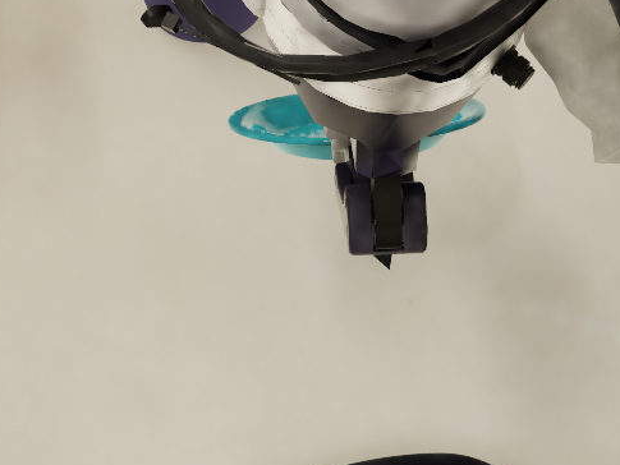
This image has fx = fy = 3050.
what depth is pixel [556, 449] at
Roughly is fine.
4 ft
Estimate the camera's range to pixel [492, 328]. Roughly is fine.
4 ft
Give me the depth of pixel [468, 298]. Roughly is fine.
4 ft
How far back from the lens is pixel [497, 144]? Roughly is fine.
4 ft
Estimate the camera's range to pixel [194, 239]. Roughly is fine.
4 ft
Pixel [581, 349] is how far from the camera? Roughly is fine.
4 ft
